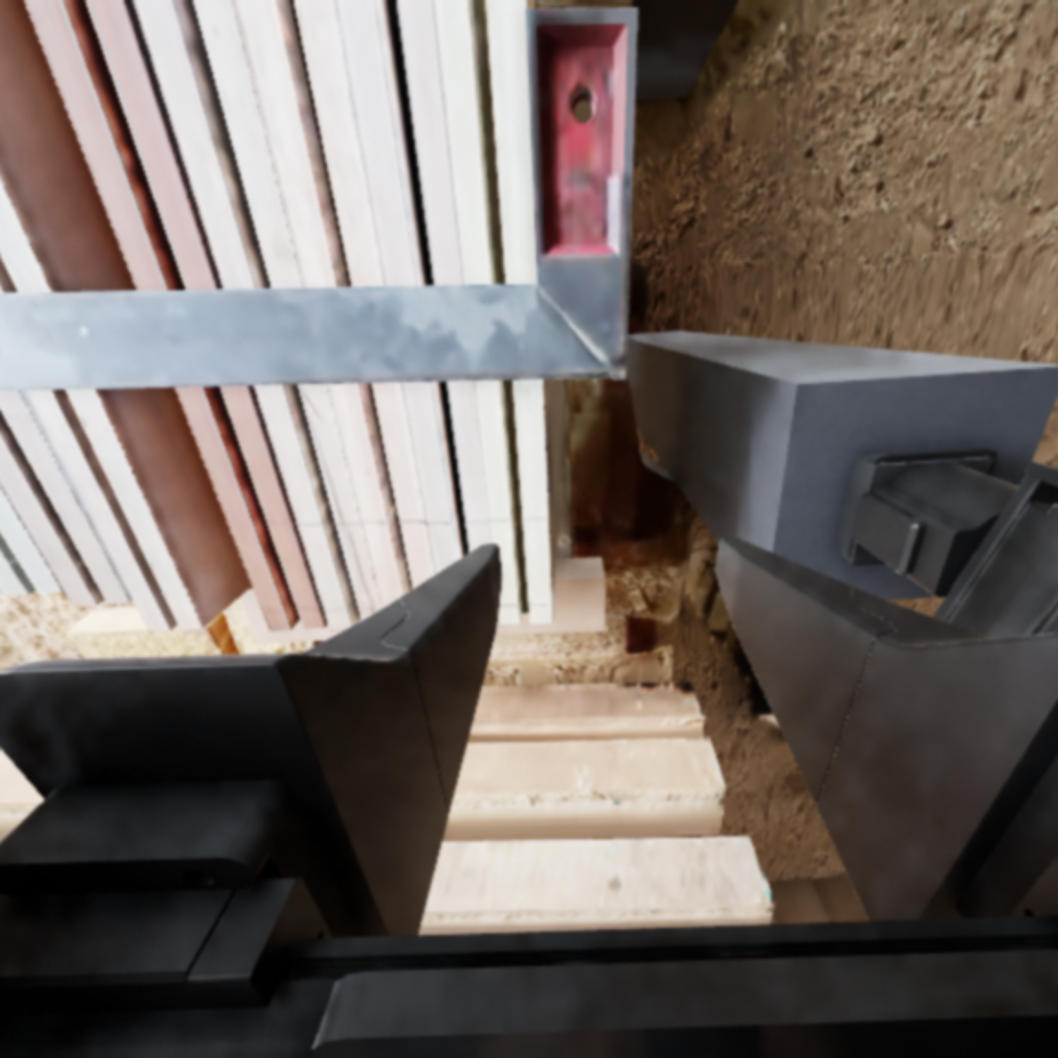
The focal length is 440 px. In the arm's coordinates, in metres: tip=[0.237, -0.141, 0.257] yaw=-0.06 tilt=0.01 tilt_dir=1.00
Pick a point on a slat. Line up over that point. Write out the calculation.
Slat: at (401, 123)
Where the gripper would land: (574, 384)
Gap right in the picture: about -0.076 m
Gap up in the picture: about 0.134 m
Picture right, in the arm's axes = (cos(yaw), sin(yaw)) = (cos(-0.06), sin(-0.06)) = (0.998, -0.060)
Picture up, in the arm's axes = (-sin(yaw), cos(yaw)) = (0.060, 0.998)
Move = gap right * picture right + gap up * picture up = -0.076 * (0.998, -0.060) + 0.134 * (0.060, 0.998) = (-0.068, 0.138) m
Target = tip + move = (0.237, -0.141) + (-0.068, 0.138) = (0.169, -0.003) m
Distance to move = sqrt((-0.068)^2 + 0.138^2) = 0.154 m
Already lined up (within 0.02 m)? 0.154 >= 0.02, so no
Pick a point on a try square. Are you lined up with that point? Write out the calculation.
Try square: at (592, 48)
Where the gripper would land: (574, 384)
Gap right in the picture: about 0.004 m
Gap up in the picture: about 0.150 m
Picture right, in the arm's axes = (cos(yaw), sin(yaw)) = (cos(-0.06), sin(-0.06)) = (0.998, -0.060)
Picture up, in the arm's axes = (-sin(yaw), cos(yaw)) = (0.060, 0.998)
Move = gap right * picture right + gap up * picture up = 0.004 * (0.998, -0.060) + 0.150 * (0.060, 0.998) = (0.013, 0.149) m
Target = tip + move = (0.237, -0.141) + (0.013, 0.149) = (0.250, 0.008) m
Distance to move = sqrt(0.013^2 + 0.149^2) = 0.150 m
Lined up (within 0.02 m)? 0.150 >= 0.02, so no
